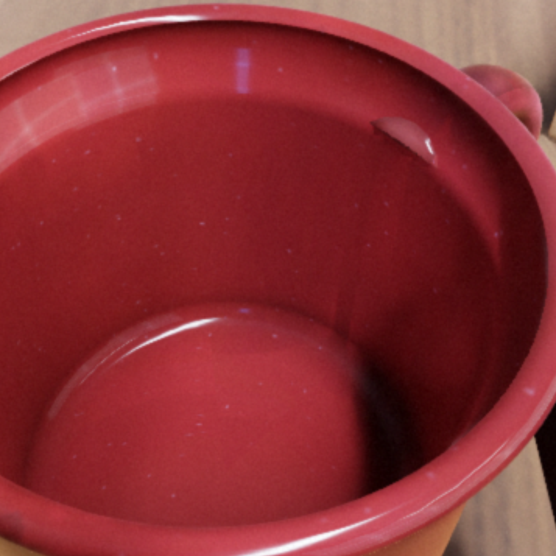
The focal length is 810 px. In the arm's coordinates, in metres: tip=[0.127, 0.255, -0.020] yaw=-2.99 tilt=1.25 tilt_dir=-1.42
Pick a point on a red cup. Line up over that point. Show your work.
Red cup: pixel (173, 408)
Spot straight below the gripper: (207, 504)
Offset right in the picture ≈ -0.008 m
Offset up in the picture ≈ 0.020 m
Picture right, in the arm's axes = (cos(yaw), sin(yaw)) = (cos(-2.99), sin(-2.99)) = (-0.989, -0.151)
Picture up, in the arm's axes = (-sin(yaw), cos(yaw)) = (0.151, -0.989)
Move = offset right * picture right + offset up * picture up = -0.008 * (-0.989, -0.151) + 0.020 * (0.151, -0.989) = (0.011, -0.019) m
New position = tip + move = (0.127, 0.255) + (0.011, -0.019) = (0.138, 0.236) m
Distance to move = sqrt(0.011^2 + (-0.019)^2) = 0.022 m
Lined up already (within 0.02 m)? 0.022 >= 0.02, so no
